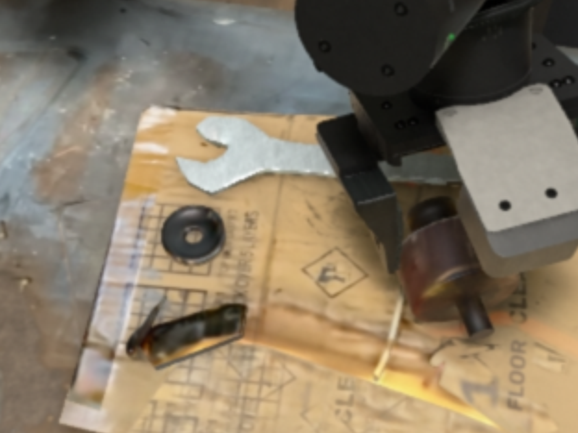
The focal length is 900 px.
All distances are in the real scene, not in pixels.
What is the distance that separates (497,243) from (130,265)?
0.903ft

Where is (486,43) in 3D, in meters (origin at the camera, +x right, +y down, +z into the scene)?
(0.085, -0.075, 0.400)

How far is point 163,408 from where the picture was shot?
21.00 inches

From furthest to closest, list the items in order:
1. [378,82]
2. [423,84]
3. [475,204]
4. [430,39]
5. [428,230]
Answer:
[428,230] → [423,84] → [475,204] → [378,82] → [430,39]

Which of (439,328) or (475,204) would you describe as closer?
(475,204)

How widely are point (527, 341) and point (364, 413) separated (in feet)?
0.346

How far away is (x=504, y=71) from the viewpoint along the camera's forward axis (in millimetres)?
412

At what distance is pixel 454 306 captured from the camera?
537 millimetres

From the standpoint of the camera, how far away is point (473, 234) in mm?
401

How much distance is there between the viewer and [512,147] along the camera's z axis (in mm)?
400

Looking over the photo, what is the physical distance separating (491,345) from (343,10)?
282mm

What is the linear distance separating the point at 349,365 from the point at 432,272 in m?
0.079

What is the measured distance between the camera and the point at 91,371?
54.6cm

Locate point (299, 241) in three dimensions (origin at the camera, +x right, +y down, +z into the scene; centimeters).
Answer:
(0.6, 1.6, 58.8)

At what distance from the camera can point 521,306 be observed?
0.561 metres

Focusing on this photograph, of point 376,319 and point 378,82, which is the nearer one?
point 378,82

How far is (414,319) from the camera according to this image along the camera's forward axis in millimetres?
558

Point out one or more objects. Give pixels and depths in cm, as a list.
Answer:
- steel open-end wrench (258, 154): 61.4 cm
- small dark block (195, 335): 54.9 cm
